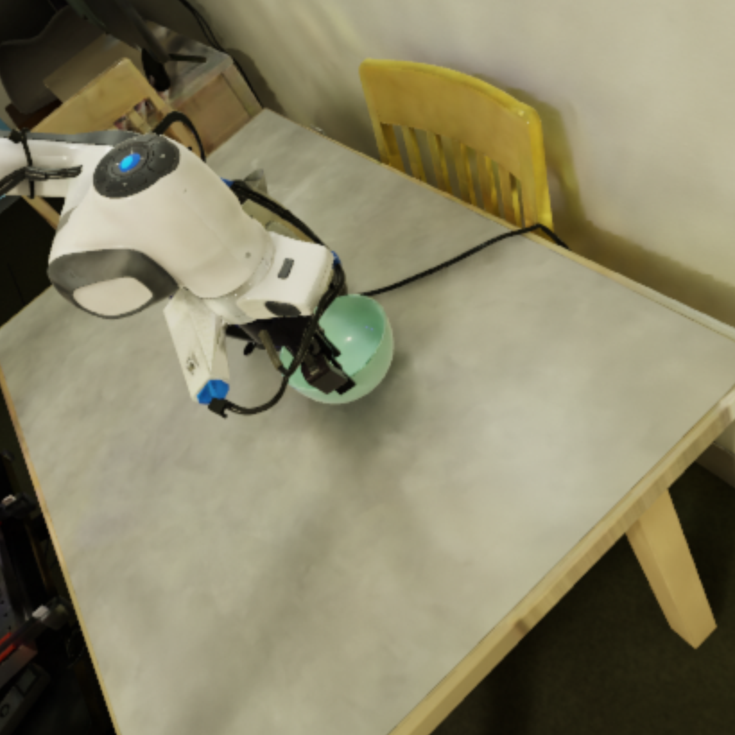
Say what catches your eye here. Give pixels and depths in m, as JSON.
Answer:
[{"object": "wooden chair", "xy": [510, 142], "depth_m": 0.956}]

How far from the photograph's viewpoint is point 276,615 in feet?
2.613

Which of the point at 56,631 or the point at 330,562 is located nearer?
the point at 330,562

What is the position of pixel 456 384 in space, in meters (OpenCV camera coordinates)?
(0.105, 0.020, 0.875)

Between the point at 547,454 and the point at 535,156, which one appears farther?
the point at 535,156

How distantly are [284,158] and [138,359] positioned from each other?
481 mm

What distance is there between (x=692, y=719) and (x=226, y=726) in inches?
33.73

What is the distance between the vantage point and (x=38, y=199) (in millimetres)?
1789

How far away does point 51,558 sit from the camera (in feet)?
7.194

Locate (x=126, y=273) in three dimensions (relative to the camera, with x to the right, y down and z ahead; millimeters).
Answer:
(-197, -77, 606)

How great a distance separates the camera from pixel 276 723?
723mm

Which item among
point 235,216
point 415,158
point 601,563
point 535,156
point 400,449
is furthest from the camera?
point 601,563

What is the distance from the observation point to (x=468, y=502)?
0.771 metres

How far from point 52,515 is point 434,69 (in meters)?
0.845

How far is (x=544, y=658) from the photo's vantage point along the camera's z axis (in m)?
1.390

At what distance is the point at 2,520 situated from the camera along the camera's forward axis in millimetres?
1158

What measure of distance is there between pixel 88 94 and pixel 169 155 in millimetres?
1409

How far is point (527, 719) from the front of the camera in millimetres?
1341
